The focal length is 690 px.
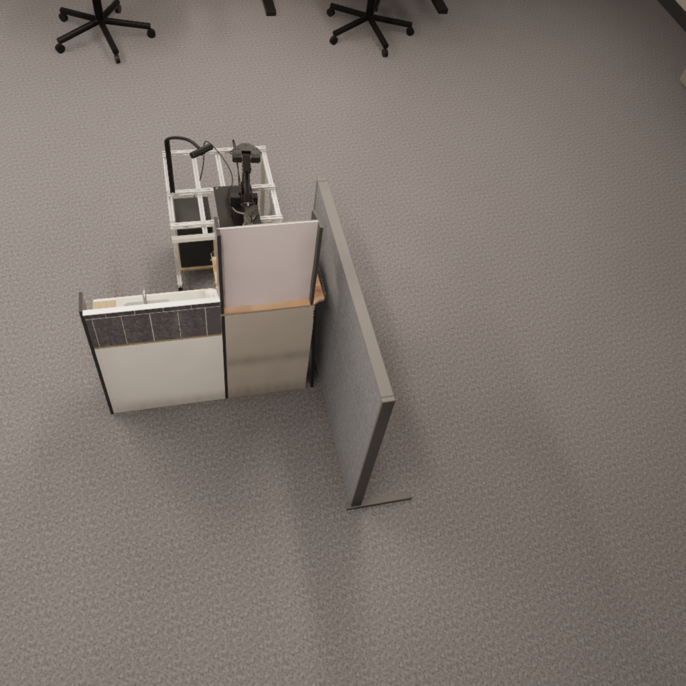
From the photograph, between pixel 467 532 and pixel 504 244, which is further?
pixel 504 244

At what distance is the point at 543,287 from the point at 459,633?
186.3 centimetres

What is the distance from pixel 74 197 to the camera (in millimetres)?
3669

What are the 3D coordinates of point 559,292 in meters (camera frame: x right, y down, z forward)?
(1.143, -0.267, 3.657)

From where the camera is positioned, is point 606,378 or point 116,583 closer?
point 116,583

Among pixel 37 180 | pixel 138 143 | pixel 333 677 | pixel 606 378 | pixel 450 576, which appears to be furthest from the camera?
pixel 138 143

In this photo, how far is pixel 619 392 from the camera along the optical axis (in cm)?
331.6

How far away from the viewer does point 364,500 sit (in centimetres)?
282.6

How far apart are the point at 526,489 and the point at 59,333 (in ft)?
7.169

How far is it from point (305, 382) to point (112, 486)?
35.76 inches

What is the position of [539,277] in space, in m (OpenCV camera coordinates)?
(1.050, -0.349, 3.704)

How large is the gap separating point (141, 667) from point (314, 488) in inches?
35.69

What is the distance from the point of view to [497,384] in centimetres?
326.2

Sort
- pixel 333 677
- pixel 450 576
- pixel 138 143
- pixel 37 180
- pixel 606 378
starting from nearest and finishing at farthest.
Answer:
pixel 333 677
pixel 450 576
pixel 606 378
pixel 37 180
pixel 138 143

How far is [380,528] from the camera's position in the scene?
2784mm

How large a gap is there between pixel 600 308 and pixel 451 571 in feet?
5.510

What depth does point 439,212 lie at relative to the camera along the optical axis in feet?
12.851

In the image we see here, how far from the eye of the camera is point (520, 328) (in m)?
3.480

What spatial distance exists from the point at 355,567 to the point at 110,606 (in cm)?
90.6

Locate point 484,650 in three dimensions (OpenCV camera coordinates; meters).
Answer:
(0.521, 1.132, 2.551)

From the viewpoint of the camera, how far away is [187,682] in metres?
2.381

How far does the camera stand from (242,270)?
8.041 feet
